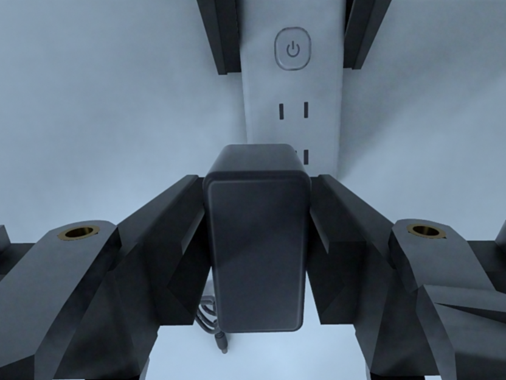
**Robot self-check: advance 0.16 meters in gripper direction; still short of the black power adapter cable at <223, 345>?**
No.

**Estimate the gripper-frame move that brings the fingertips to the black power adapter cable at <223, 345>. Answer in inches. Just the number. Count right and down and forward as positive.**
-1.3, 6.0, 3.0

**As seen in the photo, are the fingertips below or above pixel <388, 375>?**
Above.

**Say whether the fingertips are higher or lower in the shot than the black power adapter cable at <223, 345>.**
Higher.

